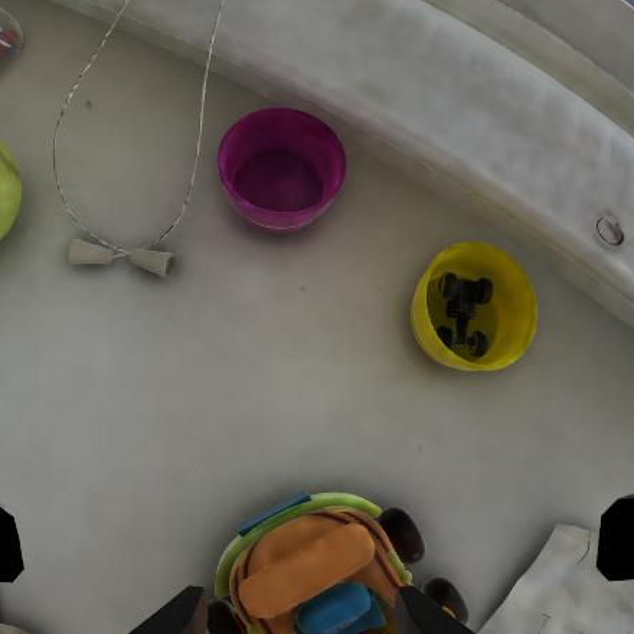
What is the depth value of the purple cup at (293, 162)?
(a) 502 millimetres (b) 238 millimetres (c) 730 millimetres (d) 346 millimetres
b
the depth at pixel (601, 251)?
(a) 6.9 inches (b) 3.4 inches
a
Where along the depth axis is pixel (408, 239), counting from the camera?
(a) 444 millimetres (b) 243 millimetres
b
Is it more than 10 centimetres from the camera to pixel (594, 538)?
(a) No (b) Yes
b
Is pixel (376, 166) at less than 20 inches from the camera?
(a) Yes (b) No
a
